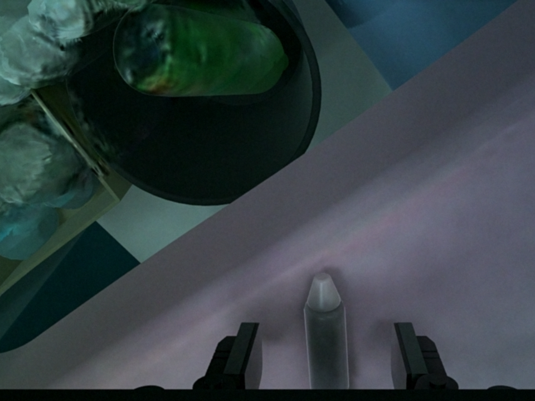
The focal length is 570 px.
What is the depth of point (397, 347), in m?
0.194
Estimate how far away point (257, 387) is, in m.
0.199
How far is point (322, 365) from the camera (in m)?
0.212
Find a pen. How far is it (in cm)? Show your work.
Position in the image: (331, 341)
Opposite edges: (306, 332), (346, 330)
Span in the image = sqrt((346 - 306)**2 + (332 - 330)**2) = 40 px
Physical span ~ 1.5 cm
Depth = focal length * physical span / span in the image = 570 * 1.5 / 40 = 21.4 cm
